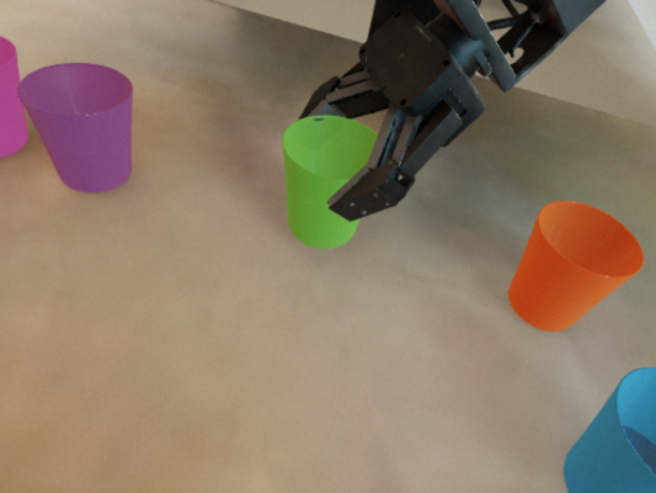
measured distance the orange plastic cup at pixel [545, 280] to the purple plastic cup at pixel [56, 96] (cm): 41.6
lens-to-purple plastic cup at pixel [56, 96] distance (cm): 41.8
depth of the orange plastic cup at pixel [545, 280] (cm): 35.9
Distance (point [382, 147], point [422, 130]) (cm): 2.9
